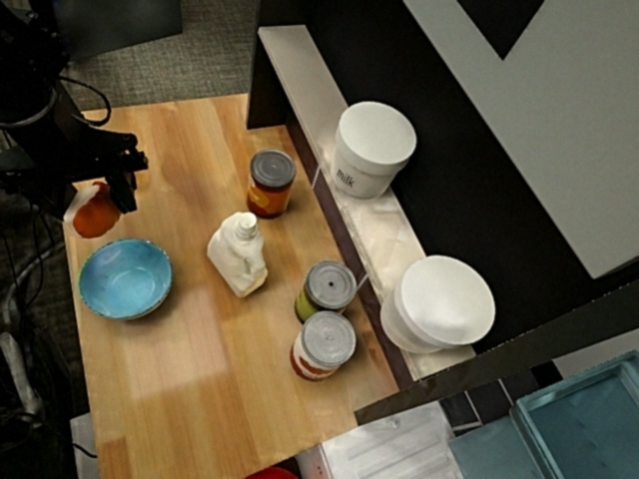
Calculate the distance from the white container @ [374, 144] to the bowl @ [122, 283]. Close to 25.2 centimetres.
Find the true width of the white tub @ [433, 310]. It's about 6.5 centimetres across.
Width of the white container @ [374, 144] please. Around 4.8 centimetres across.
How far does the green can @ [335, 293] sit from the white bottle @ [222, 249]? That's roughly 10.3 centimetres.
